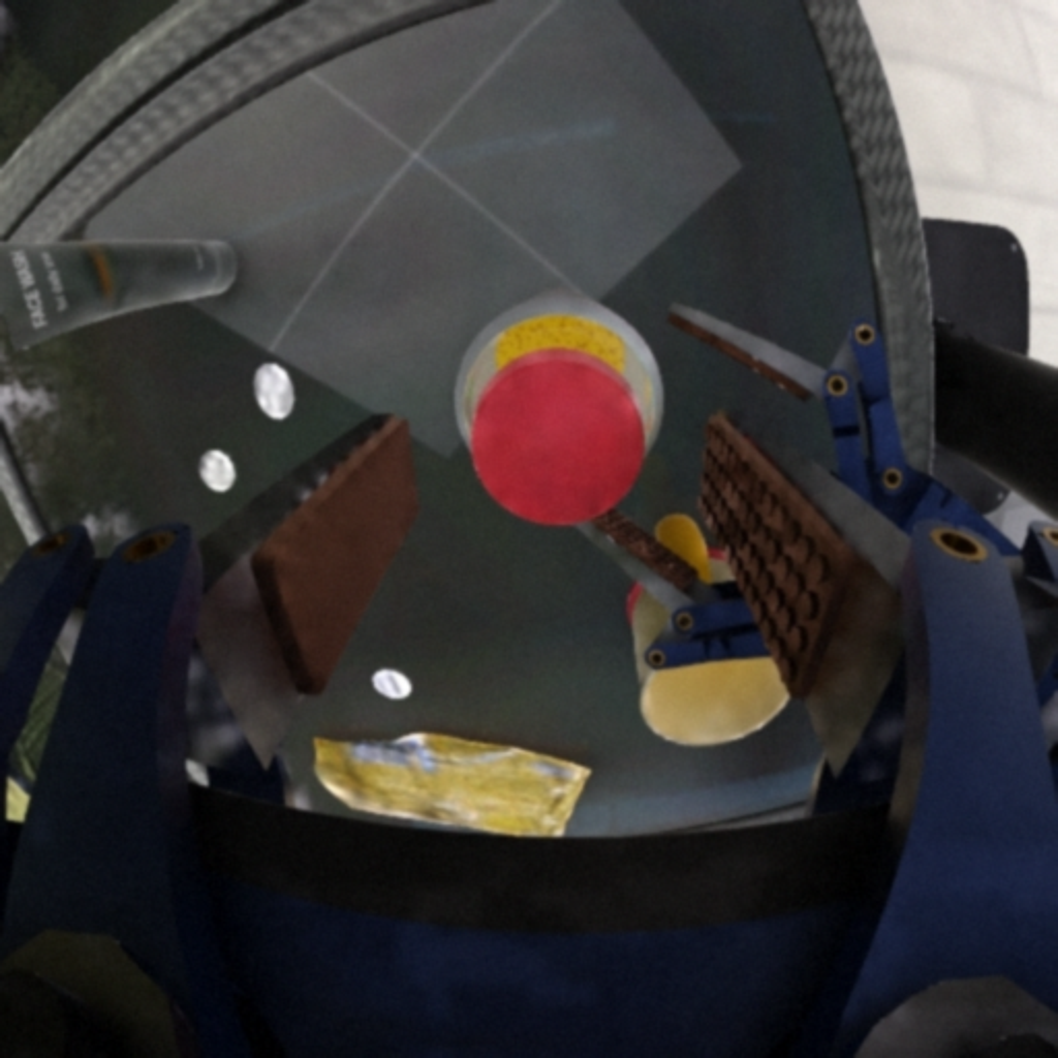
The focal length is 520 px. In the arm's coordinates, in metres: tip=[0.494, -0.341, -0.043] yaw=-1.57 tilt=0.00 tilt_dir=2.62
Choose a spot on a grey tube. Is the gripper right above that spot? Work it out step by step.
Grey tube: at (65, 275)
Going straight down, the gripper lands at: (556, 447)
Error right in the picture ≈ -0.198 m
Error up in the picture ≈ 0.073 m
Picture right, in the arm's axes = (cos(yaw), sin(yaw)) = (cos(-1.57), sin(-1.57)) = (0.001, -1.000)
Picture up, in the arm's axes = (-sin(yaw), cos(yaw)) = (1.000, 0.001)
Move = error right · picture right + error up · picture up = -0.198 · (0.001, -1.000) + 0.073 · (1.000, 0.001) = (0.073, 0.198) m
Target = tip + move = (0.494, -0.341) + (0.073, 0.198) = (0.567, -0.143) m
Distance to move = √(0.073² + 0.198²) = 0.211 m
Lined up (within 0.02 m)? 0.211 ≥ 0.02, so no
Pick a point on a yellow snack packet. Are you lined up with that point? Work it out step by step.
Yellow snack packet: at (468, 788)
Going straight down, the gripper lands at: (556, 447)
Error right in the picture ≈ -0.088 m
Error up in the picture ≈ -0.376 m
Picture right, in the arm's axes = (cos(yaw), sin(yaw)) = (cos(-1.57), sin(-1.57)) = (0.001, -1.000)
Picture up, in the arm's axes = (-sin(yaw), cos(yaw)) = (1.000, 0.001)
Move = error right · picture right + error up · picture up = -0.088 · (0.001, -1.000) + (-0.376) · (1.000, 0.001) = (-0.376, 0.088) m
Target = tip + move = (0.494, -0.341) + (-0.376, 0.088) = (0.118, -0.253) m
Distance to move = √((-0.376)² + 0.088²) = 0.386 m
Lined up (within 0.02 m)? 0.386 ≥ 0.02, so no
